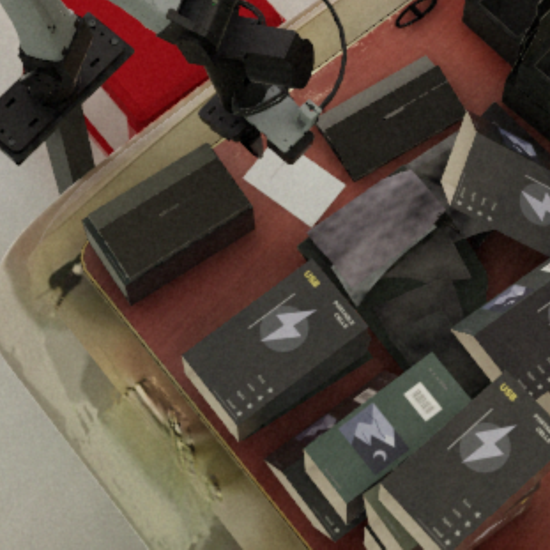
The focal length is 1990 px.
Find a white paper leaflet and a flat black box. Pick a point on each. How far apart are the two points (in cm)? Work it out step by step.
White paper leaflet: pixel (282, 184), depth ≈ 247.1 cm
Flat black box: pixel (202, 207), depth ≈ 236.8 cm
Gap in the image plane ≈ 9.8 cm
Depth gap = 247.1 - 236.8 = 10.3 cm
Distance = sqrt(gap in the image plane^2 + depth gap^2) = sqrt(9.8^2 + 10.3^2) = 14.2 cm
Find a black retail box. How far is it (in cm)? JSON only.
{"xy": [181, 257], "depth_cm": 237.6}
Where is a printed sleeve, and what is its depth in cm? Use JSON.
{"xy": [526, 186], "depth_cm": 236.5}
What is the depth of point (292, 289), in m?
2.18
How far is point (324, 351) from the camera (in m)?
2.16
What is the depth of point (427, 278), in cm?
238.6
